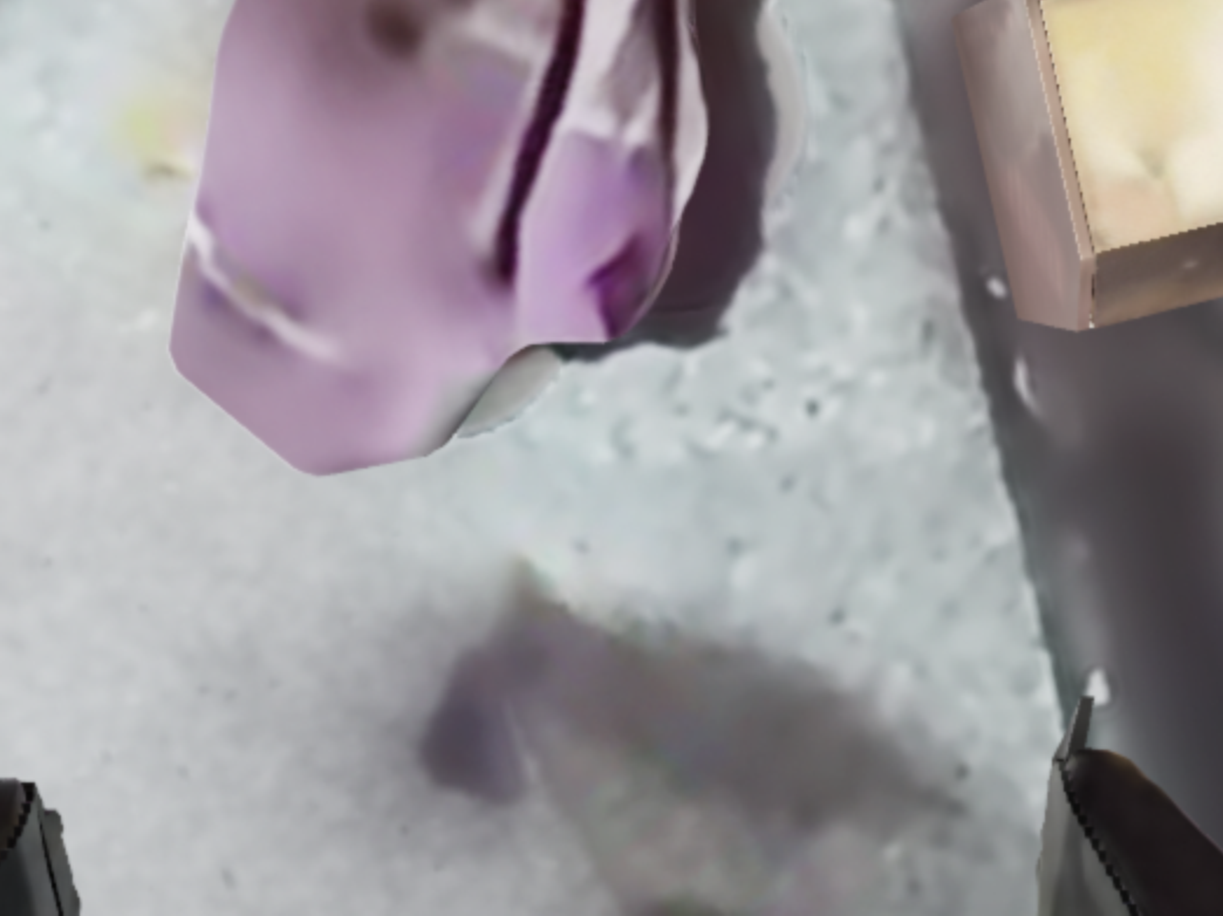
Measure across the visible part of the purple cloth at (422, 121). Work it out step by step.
True span ≈ 14.8 cm
Endpoints: (211, 85), (700, 169)
Apparent span = √((700 - 211)² + (169 - 85)²) = 496 px
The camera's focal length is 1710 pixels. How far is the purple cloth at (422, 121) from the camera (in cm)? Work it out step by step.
Distance from the camera = focal length · true span / apparent span = 1710 · 14.8 / 496 = 51.0 cm
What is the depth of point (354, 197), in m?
0.482
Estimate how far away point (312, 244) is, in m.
0.486
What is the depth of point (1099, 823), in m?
0.089
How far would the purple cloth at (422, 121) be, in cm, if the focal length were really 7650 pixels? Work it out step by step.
Distance from the camera = focal length · true span / apparent span = 7650 · 14.8 / 496 = 228.3 cm
